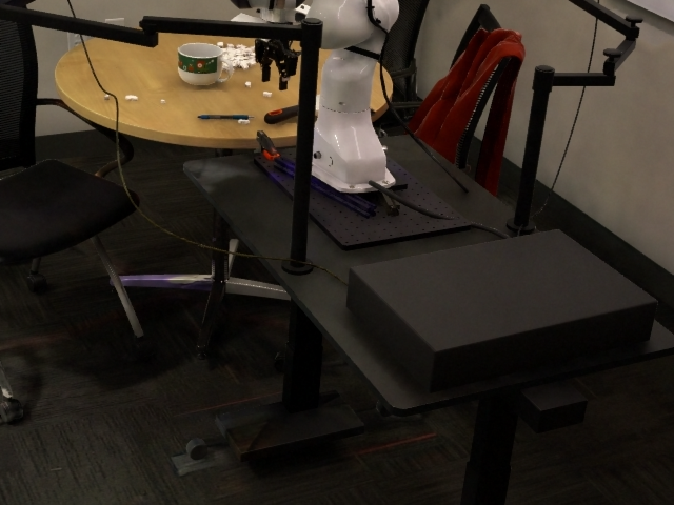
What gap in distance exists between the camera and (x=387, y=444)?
10.237ft

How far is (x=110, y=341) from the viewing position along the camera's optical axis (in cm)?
345.6

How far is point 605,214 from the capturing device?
4101 mm

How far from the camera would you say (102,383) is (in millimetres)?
3270

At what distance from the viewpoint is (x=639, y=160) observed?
12.793ft

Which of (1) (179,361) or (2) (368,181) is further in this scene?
(1) (179,361)

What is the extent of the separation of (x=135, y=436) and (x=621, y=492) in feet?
4.008

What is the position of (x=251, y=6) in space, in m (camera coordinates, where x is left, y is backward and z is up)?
(0.200, -2.840, 0.573)

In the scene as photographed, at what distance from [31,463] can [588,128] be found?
2.176 m

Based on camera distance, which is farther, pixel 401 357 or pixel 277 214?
pixel 277 214

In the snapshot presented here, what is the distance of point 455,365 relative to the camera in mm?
2003

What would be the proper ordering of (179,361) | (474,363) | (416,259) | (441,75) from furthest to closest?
(441,75), (179,361), (416,259), (474,363)

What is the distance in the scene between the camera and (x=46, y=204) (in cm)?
317.3

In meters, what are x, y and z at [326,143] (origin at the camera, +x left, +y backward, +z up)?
(0.021, -2.601, 0.232)

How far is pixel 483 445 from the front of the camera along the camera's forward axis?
2.237 meters

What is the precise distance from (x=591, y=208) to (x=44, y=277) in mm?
1831

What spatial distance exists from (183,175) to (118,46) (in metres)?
1.041
